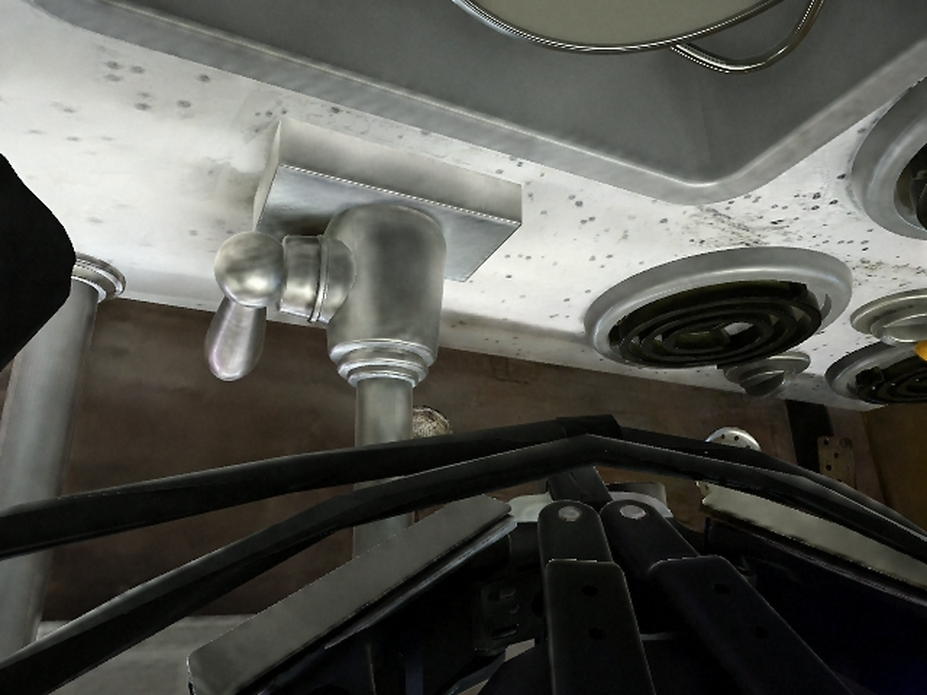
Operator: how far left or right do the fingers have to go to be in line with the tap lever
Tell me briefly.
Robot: It's 86 mm left.
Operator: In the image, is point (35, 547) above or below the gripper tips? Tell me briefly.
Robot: Point (35, 547) appears below the gripper tips in the image.
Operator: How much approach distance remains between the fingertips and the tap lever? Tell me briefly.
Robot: Around 59 mm to go.
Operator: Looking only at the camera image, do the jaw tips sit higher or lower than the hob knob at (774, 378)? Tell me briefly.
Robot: In the camera image, the jaw tips appear lower than the hob knob at (774, 378).
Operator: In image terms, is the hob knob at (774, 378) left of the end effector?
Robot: no
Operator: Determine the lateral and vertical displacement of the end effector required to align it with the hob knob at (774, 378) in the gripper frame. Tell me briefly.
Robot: Go 192 mm right and 63 mm down.
